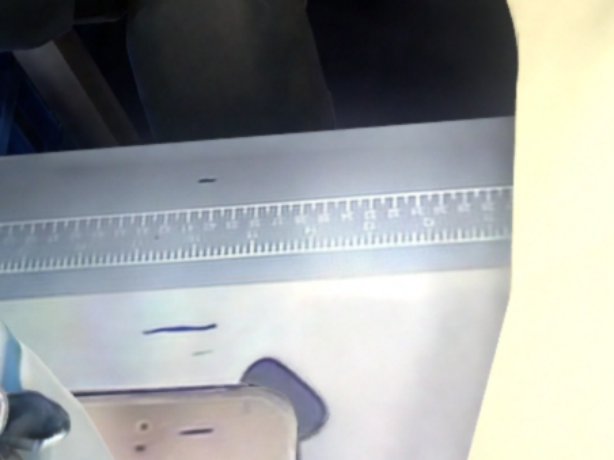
The camera is separated from point (x=336, y=14) by 173.2 centimeters.
Point (x=201, y=432) is at a depth of 72.9 centimeters.
Of point (x=314, y=212) and point (x=116, y=40), the camera is closer to point (x=314, y=212).
From the viewpoint of this photo, point (x=74, y=198) is 79.5 centimeters away.
Between point (x=201, y=432) and point (x=74, y=198), the distance is 13.1 centimeters.
The real-world distance between point (x=336, y=14) and point (x=49, y=117) is approximately 29.4 centimeters.
